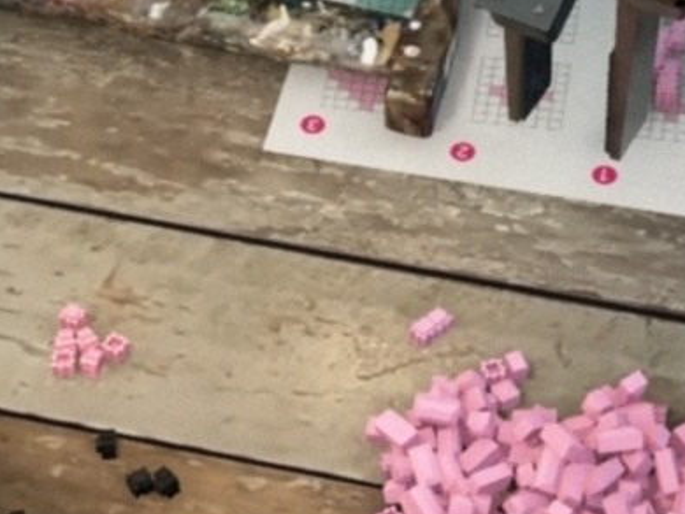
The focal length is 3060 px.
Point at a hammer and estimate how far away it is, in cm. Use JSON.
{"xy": [253, 25], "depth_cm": 117.9}
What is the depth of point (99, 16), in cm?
119.4
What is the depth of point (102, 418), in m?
1.082
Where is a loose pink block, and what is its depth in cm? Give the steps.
Location: (439, 320)
Edge pixels: (414, 338), (447, 315)
Span in the image = √((447 - 414)² + (338 - 315)²) = 40 px
Real span ≈ 1.5 cm
Distance = focal length × real span / span in the image = 3060 × 1.5 / 40 = 114.8 cm
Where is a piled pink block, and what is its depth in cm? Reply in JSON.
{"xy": [431, 511], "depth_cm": 102.4}
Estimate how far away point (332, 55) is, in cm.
117.5
